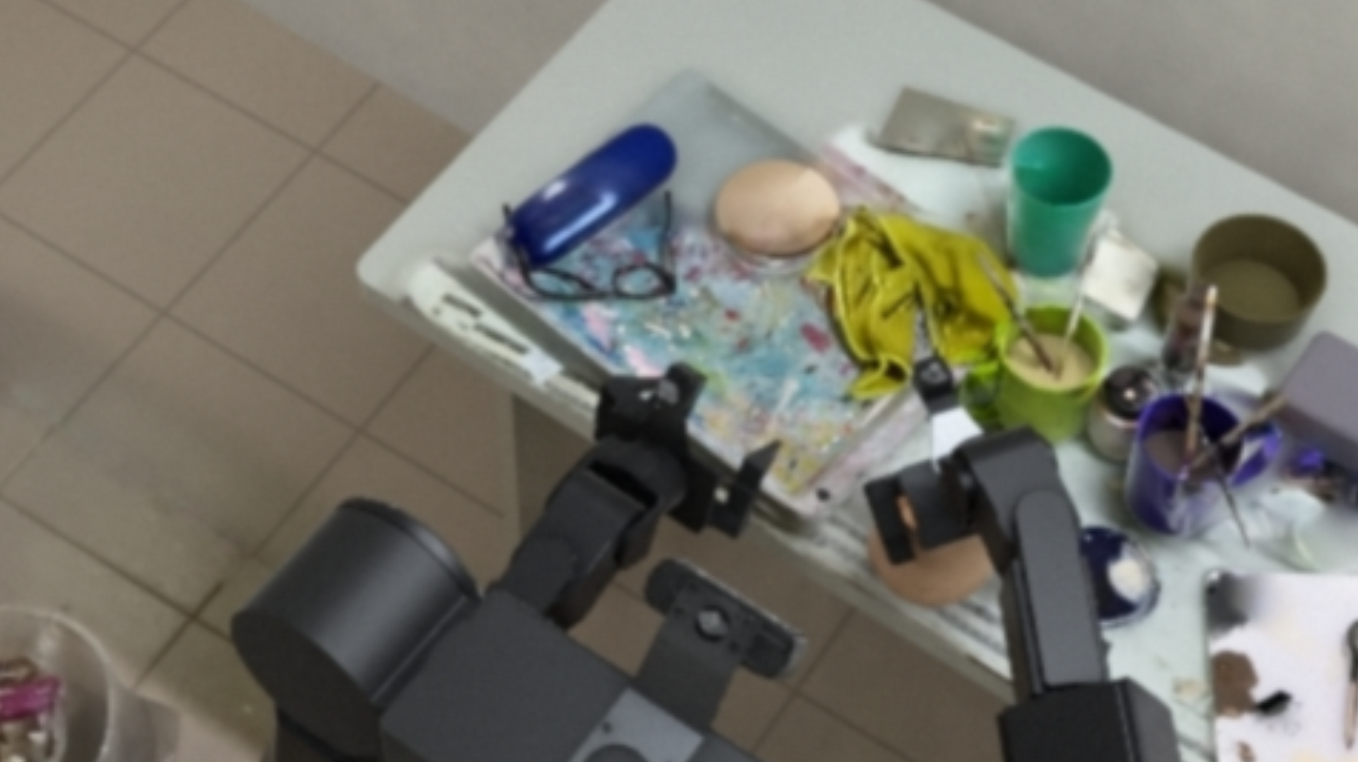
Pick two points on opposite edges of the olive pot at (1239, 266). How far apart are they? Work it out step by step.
Real span ≈ 12.2 cm
Edges: (1256, 214), (1256, 350)
Apparent span = 350 − 214 = 136 px
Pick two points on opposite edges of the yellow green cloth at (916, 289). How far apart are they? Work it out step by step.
Real span ≈ 14.3 cm
Edges: (839, 316), (998, 261)
Apparent span = √((998 − 839)² + (316 − 261)²) = 168 px
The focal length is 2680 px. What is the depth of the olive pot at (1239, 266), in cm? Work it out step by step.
Distance = focal length × real span ÷ apparent span = 2680 × 12.2 ÷ 136 = 240.4 cm
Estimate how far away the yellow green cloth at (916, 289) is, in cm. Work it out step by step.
Distance = focal length × real span ÷ apparent span = 2680 × 14.3 ÷ 168 = 228.1 cm
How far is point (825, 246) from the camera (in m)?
2.333
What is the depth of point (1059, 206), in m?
2.243
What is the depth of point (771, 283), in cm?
233.0
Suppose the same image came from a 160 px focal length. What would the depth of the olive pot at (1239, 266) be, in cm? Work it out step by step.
Distance = focal length × real span ÷ apparent span = 160 × 12.2 ÷ 136 = 14.4 cm
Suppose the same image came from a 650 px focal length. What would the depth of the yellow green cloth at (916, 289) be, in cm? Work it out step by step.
Distance = focal length × real span ÷ apparent span = 650 × 14.3 ÷ 168 = 55.3 cm
